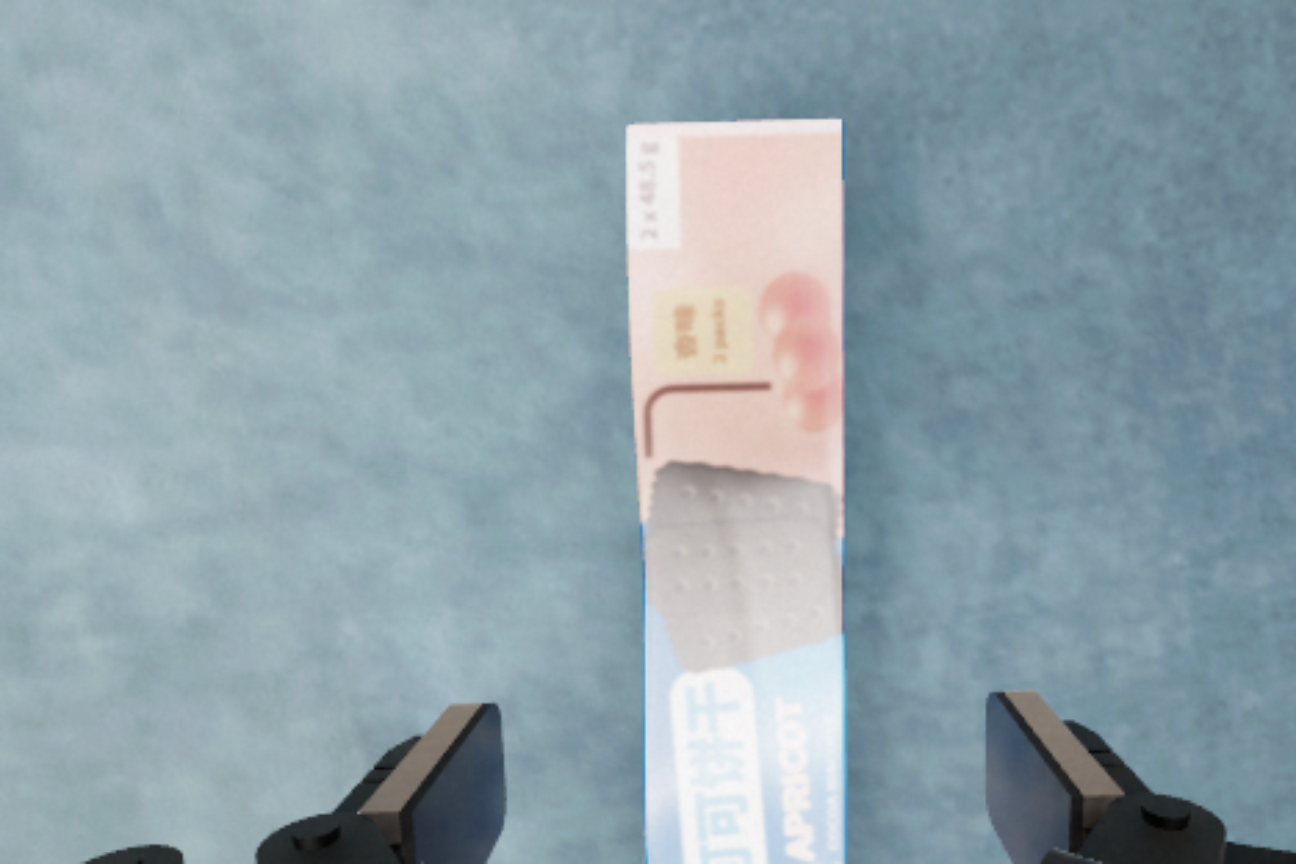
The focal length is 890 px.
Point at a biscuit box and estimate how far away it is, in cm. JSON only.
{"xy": [710, 308], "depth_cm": 20.5}
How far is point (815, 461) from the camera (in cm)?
20.9
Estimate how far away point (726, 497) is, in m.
0.21
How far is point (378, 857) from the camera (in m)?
0.10
